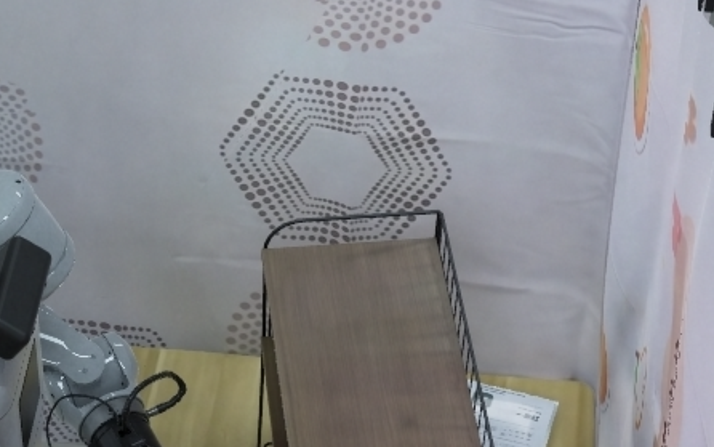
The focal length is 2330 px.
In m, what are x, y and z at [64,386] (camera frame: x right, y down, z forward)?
(-0.329, 0.184, 2.617)

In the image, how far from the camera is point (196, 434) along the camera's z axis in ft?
9.329

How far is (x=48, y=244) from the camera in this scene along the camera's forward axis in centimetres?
243.1

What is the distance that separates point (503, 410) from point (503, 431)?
0.105 ft

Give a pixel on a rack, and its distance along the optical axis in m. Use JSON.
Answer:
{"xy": [341, 335], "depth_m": 2.379}

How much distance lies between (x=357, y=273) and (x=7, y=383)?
413mm

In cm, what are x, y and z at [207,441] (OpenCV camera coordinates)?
(-18.2, 26.5, 283.7)

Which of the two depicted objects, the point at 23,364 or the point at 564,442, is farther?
the point at 564,442

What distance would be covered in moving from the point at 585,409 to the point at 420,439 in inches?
25.62

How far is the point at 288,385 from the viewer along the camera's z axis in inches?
91.66

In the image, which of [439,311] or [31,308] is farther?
[439,311]

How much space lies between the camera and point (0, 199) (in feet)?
7.876

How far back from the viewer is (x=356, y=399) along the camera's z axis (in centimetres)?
231.7

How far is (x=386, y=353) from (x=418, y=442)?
12.2cm

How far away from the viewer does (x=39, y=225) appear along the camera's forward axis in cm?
242.1

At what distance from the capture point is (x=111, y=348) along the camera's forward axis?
8.686 ft

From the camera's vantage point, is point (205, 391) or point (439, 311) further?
point (205, 391)

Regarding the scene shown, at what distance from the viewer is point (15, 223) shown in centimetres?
239.2
